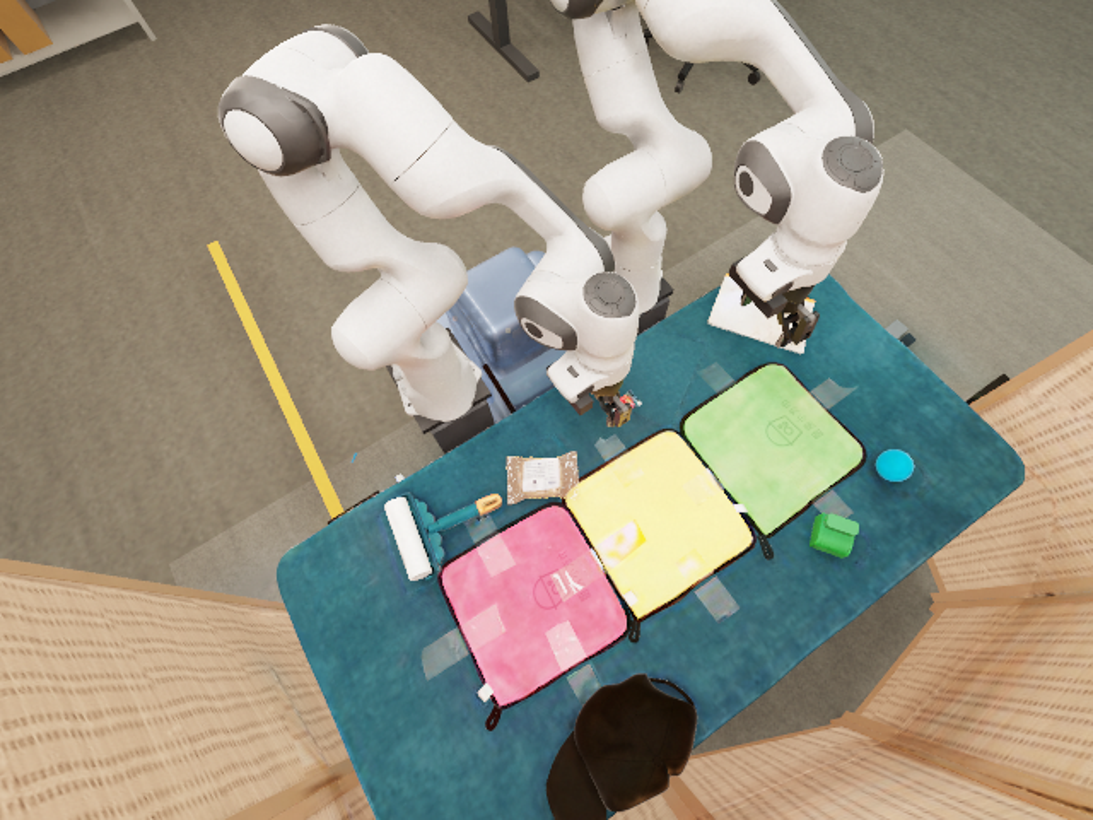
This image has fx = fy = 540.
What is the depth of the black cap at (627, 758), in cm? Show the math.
Physical span ~ 17.3 cm
Endpoints: (574, 729), (669, 781)
Span in pixels = sqrt((669 - 574)**2 + (781 - 729)**2) = 108 px
Depth = focal length * physical span / span in pixels = 540 * 17.3 / 108 = 86.5 cm
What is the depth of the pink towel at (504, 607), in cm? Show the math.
Physical span ~ 38.1 cm
Endpoints: (423, 664), (593, 546)
Span in pixels = sqrt((593 - 423)**2 + (664 - 546)**2) = 207 px
Depth = focal length * physical span / span in pixels = 540 * 38.1 / 207 = 99.4 cm
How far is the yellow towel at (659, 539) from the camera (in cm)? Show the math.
Physical span ~ 29.6 cm
Endpoints: (599, 464), (696, 584)
Span in pixels = sqrt((696 - 599)**2 + (584 - 464)**2) = 154 px
Depth = focal length * physical span / span in pixels = 540 * 29.6 / 154 = 103.8 cm
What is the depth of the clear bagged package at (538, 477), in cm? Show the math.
Physical span ~ 14.6 cm
Endpoints: (507, 479), (578, 475)
Span in pixels = sqrt((578 - 507)**2 + (479 - 475)**2) = 71 px
Depth = focal length * physical span / span in pixels = 540 * 14.6 / 71 = 111.0 cm
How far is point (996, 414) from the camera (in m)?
1.362
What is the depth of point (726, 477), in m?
1.115
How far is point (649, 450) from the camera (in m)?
1.145
